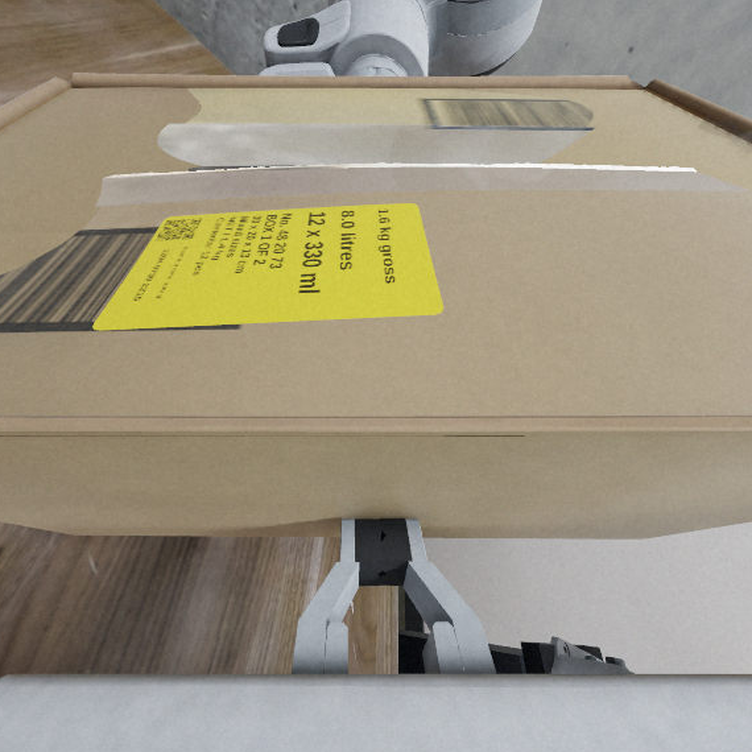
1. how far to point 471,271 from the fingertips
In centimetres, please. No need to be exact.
9
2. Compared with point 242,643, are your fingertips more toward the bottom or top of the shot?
top
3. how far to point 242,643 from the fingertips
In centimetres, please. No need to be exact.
20
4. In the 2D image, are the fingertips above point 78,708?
yes
